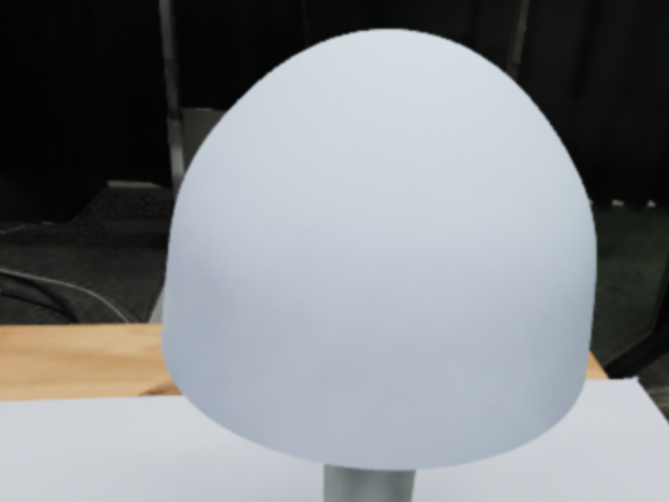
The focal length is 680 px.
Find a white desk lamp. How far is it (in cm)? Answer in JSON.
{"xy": [389, 212], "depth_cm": 10.0}
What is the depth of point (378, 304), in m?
0.10
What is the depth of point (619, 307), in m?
1.71
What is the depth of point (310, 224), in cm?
10.1
